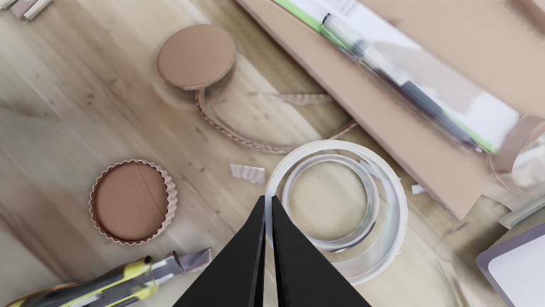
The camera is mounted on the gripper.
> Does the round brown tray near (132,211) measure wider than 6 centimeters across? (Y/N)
Y
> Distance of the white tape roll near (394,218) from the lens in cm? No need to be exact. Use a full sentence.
In camera coordinates, the white tape roll near (394,218) has a depth of 11 centimeters.
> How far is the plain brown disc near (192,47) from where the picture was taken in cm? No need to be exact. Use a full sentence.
In this image, the depth of the plain brown disc near (192,47) is roughly 15 centimeters.
